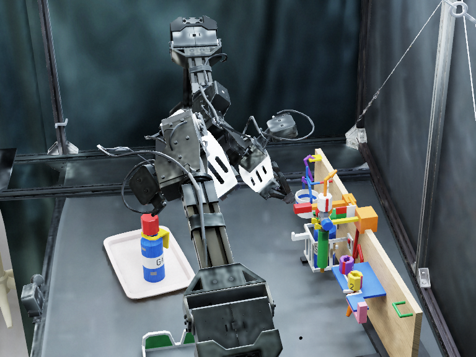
Give your best guess for how wide the cylinder located at [151, 276] is. Reply in plain English.
Answer:
It's about 4 centimetres across.
